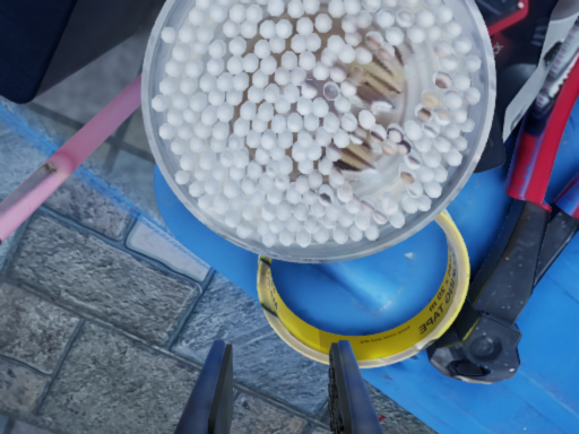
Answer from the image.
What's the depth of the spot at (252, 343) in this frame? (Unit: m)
0.891 meters
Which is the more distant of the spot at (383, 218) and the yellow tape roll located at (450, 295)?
the yellow tape roll located at (450, 295)
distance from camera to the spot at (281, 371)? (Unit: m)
0.911 meters
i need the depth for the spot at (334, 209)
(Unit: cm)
18.7 centimeters
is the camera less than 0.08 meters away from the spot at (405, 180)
no
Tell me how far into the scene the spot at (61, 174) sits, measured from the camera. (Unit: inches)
16.5 inches
